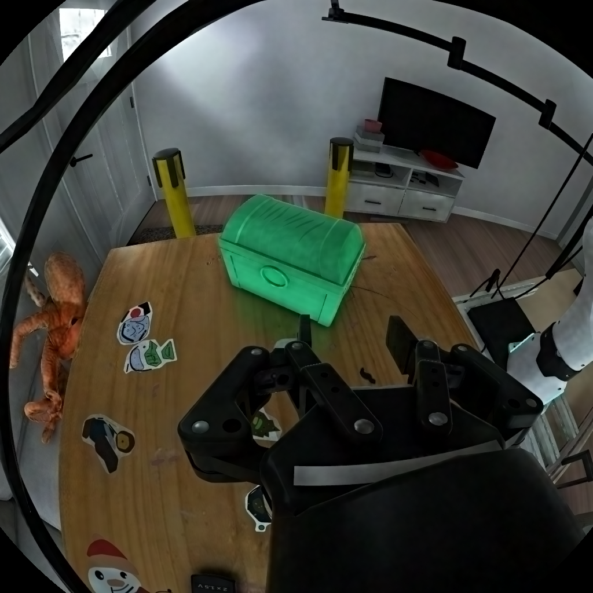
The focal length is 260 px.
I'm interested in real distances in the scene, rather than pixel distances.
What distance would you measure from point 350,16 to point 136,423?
2.183ft

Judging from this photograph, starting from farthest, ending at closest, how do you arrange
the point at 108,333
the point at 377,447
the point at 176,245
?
the point at 176,245, the point at 108,333, the point at 377,447

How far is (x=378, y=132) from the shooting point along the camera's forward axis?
5.206ft

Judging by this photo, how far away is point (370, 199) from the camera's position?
1.876 metres

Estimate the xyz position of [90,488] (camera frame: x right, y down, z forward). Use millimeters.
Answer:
(-196, 183, 141)

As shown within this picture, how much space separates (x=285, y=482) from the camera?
54mm

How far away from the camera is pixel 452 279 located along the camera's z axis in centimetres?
170.5

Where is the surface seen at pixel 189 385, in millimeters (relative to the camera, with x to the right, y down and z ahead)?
(-104, 86, 227)

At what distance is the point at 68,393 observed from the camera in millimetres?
196

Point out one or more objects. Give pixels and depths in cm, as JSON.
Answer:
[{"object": "green box", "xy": [255, 242], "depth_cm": 23.9}]

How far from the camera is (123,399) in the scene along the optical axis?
0.207 m

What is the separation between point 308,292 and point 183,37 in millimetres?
234

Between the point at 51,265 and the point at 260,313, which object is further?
the point at 51,265

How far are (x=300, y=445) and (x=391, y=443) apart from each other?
2.7 centimetres

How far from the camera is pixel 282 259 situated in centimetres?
23.8

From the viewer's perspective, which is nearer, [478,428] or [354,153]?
[478,428]

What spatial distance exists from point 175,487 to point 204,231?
1.898 m

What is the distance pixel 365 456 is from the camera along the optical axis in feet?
0.202
